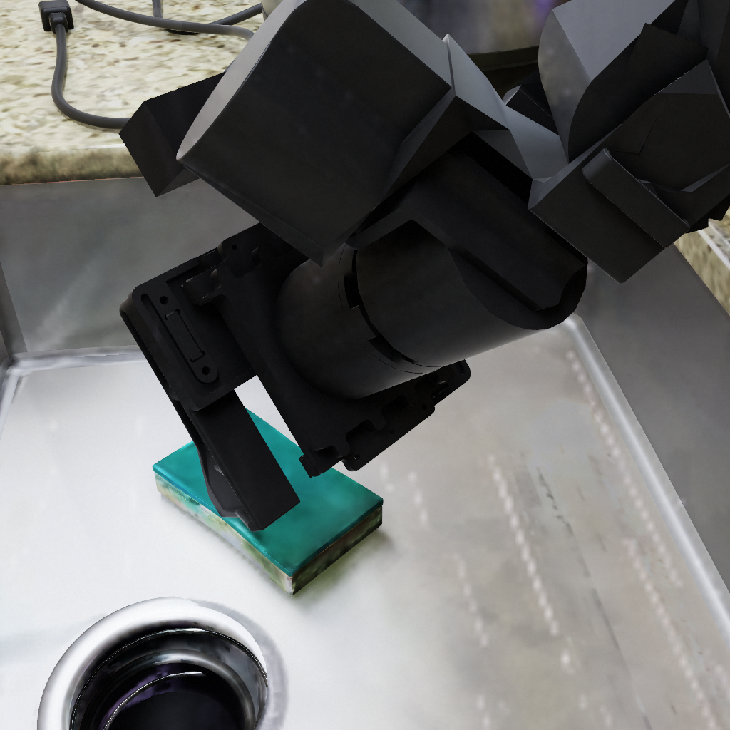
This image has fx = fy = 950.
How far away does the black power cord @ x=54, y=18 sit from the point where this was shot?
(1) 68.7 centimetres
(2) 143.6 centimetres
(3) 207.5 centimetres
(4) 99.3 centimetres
(1)
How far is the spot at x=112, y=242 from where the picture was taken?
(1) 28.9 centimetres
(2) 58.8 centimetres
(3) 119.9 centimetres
(2)
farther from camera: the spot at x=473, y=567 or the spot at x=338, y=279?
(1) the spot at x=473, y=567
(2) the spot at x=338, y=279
(1)
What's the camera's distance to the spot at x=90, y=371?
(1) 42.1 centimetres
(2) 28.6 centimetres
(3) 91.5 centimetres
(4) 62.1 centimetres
(4)
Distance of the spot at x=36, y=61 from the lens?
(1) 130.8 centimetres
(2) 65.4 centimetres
(2)
